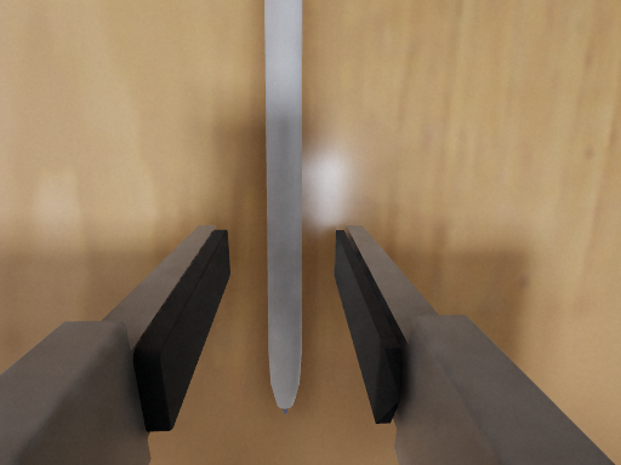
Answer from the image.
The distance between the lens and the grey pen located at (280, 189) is 82 millimetres.
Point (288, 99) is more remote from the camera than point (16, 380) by 52 millimetres.
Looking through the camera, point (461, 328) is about 36 millimetres away.
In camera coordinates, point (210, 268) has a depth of 62 millimetres.
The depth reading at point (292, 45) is 78 millimetres.
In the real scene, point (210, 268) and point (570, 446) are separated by 55 millimetres, point to point.
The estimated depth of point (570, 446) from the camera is 23 millimetres.
